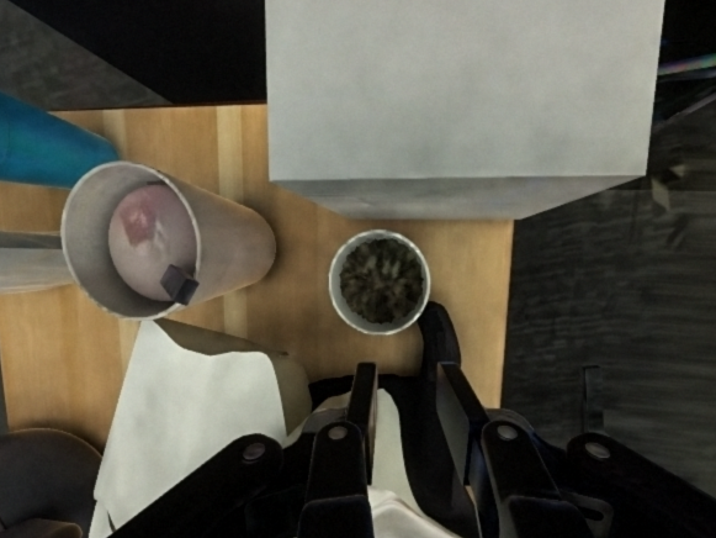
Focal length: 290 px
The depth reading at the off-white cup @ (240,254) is 236 millimeters.
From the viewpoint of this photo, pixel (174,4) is 542 millimeters away.
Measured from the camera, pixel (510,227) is 258 millimeters away.
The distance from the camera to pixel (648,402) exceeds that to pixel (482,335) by 801 millimeters.
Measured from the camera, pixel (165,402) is 211 millimeters away.
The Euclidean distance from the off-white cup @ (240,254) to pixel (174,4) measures 561 millimeters.
